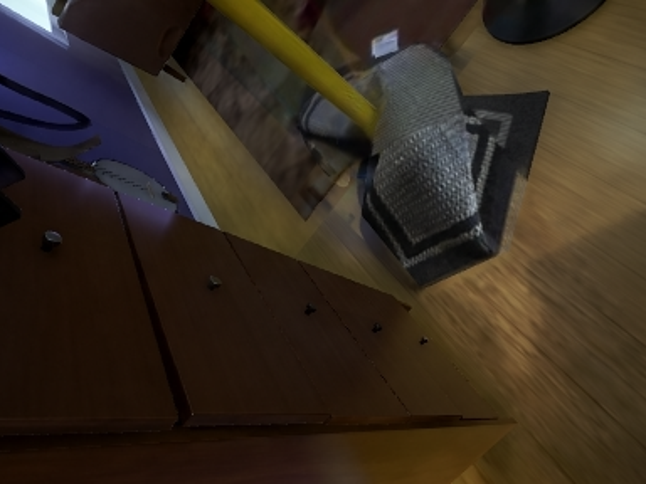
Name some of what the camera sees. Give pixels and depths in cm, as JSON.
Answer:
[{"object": "barrier post", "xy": [355, 115], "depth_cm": 129.4}]

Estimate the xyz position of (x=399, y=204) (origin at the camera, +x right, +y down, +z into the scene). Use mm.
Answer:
(213, -106, 1197)

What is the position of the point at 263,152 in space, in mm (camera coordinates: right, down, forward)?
(-246, -370, 1759)

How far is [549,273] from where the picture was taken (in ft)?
3.065

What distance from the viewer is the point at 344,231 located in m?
1.355

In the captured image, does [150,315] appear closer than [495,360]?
Yes

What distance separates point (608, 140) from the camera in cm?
93.6

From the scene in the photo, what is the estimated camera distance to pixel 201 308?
18.03 inches

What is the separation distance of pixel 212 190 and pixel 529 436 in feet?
5.060

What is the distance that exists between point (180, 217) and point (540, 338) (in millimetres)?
762

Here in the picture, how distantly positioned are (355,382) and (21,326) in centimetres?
38.0

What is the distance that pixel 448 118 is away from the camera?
115.3 cm

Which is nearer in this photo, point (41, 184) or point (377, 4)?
point (41, 184)

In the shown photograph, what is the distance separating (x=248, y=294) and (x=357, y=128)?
0.947 m

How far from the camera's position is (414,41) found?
1.387 metres

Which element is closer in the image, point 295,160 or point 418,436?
point 418,436

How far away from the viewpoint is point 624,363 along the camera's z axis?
0.805 m

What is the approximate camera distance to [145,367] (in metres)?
0.346
